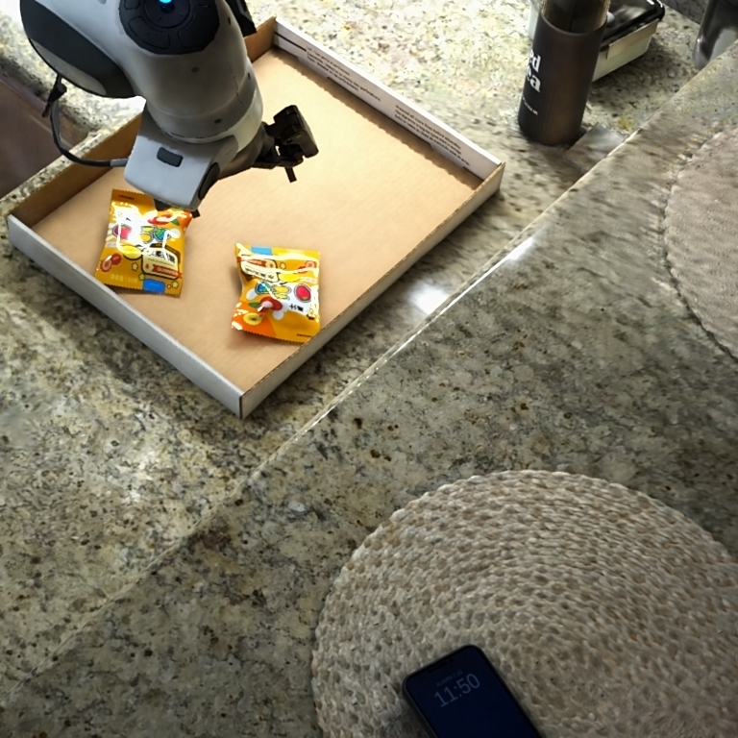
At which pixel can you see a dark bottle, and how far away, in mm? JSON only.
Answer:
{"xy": [559, 45], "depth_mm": 1700}

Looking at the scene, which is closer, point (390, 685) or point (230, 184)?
point (390, 685)

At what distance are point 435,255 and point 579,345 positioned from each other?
256 mm

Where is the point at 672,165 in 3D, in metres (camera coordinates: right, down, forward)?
(0.301, -0.202, 1.652)

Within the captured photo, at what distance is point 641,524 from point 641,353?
184mm

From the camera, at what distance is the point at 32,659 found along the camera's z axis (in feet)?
4.659

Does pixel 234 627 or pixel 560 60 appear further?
pixel 560 60

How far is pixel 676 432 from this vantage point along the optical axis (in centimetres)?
146.2

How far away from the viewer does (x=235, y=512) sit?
4.540ft

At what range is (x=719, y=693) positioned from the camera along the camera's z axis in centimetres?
131.3

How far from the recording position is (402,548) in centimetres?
136.9

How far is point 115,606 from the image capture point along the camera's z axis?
1326 millimetres

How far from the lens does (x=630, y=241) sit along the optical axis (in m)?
1.589

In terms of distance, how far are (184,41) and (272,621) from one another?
1.516 feet

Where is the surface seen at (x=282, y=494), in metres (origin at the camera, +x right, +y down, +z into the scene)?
(-0.073, 0.105, 1.397)

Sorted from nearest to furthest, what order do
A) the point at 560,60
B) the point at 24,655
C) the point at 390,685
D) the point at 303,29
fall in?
1. the point at 390,685
2. the point at 24,655
3. the point at 560,60
4. the point at 303,29

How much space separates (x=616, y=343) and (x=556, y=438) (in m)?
0.123

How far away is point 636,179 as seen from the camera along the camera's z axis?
163.7 cm
